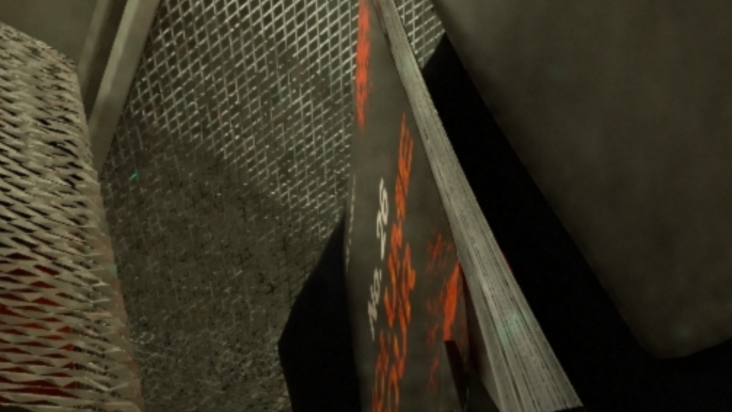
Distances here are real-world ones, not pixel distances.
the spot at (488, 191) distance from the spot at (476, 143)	0.8 inches
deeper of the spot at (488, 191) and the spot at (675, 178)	The spot at (488, 191)
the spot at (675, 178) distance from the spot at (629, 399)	2.8 inches
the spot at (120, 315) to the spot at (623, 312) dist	5.3 inches
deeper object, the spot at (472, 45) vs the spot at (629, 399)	The spot at (472, 45)
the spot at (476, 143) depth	12.0 inches
